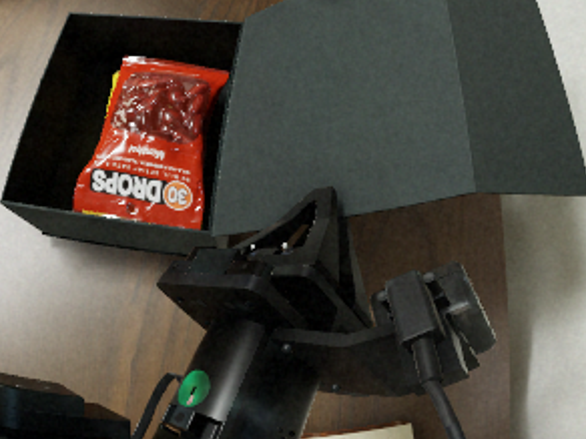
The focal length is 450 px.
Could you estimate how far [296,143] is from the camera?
0.945 feet

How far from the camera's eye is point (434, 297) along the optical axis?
154 millimetres

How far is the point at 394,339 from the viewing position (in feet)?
0.509

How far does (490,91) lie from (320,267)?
5.55 inches

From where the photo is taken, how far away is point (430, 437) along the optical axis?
0.348 metres

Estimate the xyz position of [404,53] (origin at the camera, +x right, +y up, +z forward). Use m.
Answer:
(0.068, 0.103, 0.255)

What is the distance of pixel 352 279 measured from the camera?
0.219 m

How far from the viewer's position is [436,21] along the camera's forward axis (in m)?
0.247

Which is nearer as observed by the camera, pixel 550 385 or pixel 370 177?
pixel 370 177

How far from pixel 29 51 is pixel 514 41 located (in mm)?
513

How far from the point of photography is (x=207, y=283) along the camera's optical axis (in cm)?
17.6

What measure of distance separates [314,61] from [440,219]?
0.201 m

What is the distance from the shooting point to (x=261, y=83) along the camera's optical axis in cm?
32.7

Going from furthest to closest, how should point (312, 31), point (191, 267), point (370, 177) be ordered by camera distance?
point (312, 31)
point (370, 177)
point (191, 267)

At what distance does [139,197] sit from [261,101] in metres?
0.131

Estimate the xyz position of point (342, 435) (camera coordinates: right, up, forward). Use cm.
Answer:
(3.1, -17.3, 32.7)

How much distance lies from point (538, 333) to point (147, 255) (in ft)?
1.320

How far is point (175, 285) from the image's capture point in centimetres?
18.9

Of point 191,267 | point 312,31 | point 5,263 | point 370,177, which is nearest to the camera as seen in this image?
point 191,267

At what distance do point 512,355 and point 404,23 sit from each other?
0.415 meters

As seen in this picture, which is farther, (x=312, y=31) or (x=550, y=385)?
(x=550, y=385)

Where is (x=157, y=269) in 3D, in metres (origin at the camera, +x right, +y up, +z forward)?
(-0.120, -0.047, 0.385)
